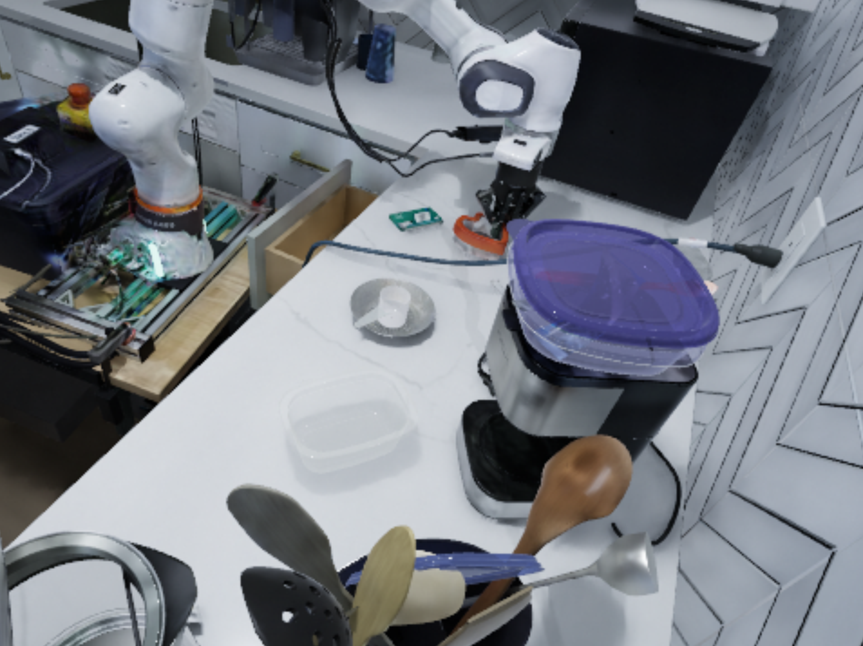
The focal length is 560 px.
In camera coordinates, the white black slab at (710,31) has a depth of 102 cm.
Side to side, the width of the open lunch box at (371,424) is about 16 cm.
